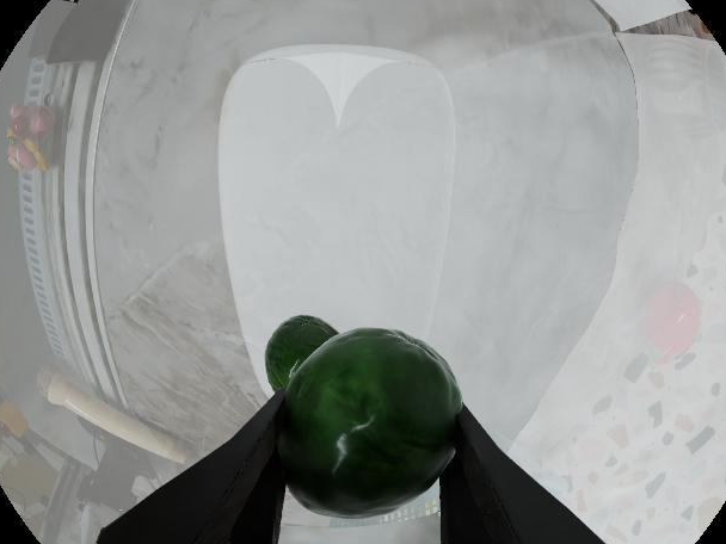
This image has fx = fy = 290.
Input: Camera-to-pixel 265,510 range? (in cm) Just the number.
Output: 6.8
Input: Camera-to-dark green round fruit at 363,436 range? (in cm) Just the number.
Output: 6.6
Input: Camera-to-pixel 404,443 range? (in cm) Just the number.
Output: 6.7
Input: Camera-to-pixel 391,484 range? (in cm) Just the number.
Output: 6.6
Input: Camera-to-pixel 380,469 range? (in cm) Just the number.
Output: 6.5
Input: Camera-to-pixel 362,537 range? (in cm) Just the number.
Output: 14.7
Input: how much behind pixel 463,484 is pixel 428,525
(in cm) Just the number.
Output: 7.7
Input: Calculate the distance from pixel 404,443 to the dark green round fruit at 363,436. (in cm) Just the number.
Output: 1.1
